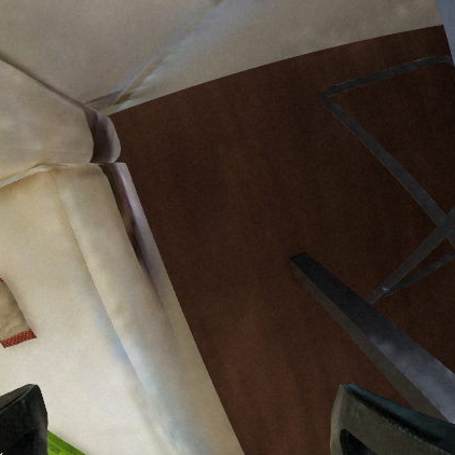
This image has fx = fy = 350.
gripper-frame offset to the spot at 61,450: 147 mm left, 289 mm down, 200 mm forward
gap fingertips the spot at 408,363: 362 mm
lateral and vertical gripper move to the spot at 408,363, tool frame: 248 mm right, 172 mm down
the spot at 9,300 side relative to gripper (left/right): left
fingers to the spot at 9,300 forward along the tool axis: 211 mm
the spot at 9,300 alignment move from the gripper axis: 171 mm left, 84 mm down
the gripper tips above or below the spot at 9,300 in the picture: below
